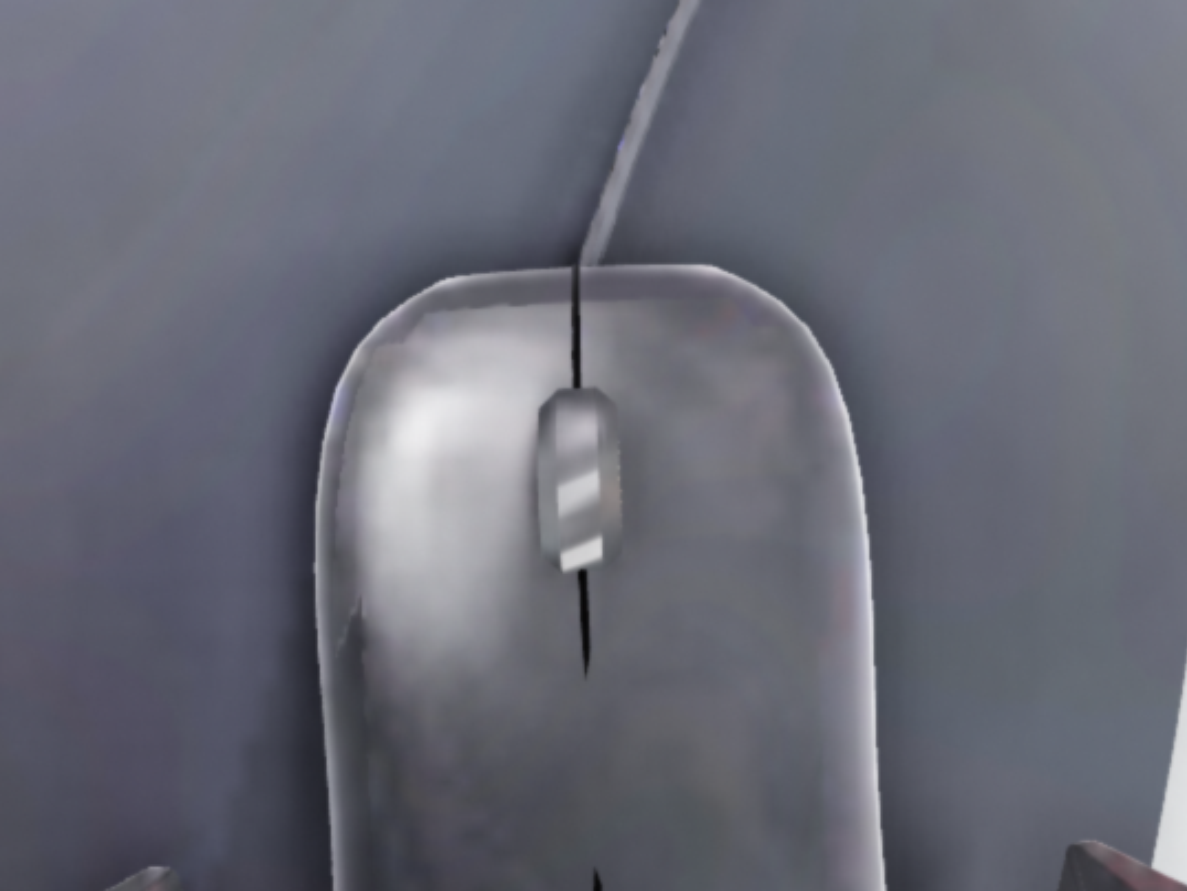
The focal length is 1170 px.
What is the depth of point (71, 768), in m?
0.129
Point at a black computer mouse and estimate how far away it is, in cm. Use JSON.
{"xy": [603, 773], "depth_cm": 9.4}
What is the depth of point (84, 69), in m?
0.129
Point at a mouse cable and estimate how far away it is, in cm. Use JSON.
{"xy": [636, 124], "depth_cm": 12.4}
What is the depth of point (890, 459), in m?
0.130
